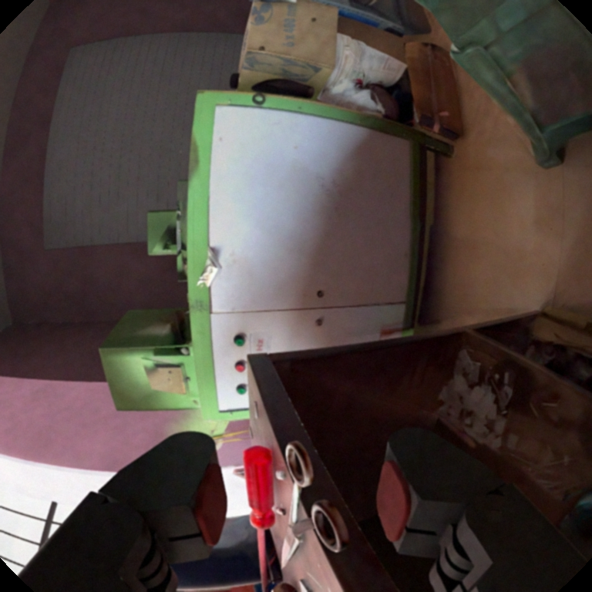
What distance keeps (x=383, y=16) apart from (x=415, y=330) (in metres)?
1.339

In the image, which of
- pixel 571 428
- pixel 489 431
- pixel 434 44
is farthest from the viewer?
pixel 434 44

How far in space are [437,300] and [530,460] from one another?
0.736 meters

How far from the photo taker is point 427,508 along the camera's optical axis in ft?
0.213

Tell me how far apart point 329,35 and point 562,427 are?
40.93 inches

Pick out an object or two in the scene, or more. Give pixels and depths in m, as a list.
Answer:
- silver scissors [341, 542]: 0.075 m
- red screwdriver [261, 483]: 0.178 m
- brown package [432, 118]: 0.660 m

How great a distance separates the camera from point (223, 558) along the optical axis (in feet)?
0.715

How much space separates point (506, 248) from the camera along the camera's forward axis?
61.3 centimetres

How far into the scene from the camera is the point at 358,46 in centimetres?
58.8

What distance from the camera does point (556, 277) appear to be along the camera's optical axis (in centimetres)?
46.5

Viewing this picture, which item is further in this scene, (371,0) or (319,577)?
(371,0)

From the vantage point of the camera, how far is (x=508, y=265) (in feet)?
2.012

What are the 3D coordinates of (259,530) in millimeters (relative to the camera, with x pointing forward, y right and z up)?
(192, -35, -226)

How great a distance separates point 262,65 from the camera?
585 millimetres

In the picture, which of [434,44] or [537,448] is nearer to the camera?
[537,448]

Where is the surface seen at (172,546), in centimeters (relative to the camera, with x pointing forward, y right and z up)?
(6.3, -4.6, -9.2)

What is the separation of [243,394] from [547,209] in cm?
96.4

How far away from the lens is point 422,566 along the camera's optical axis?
0.332 m
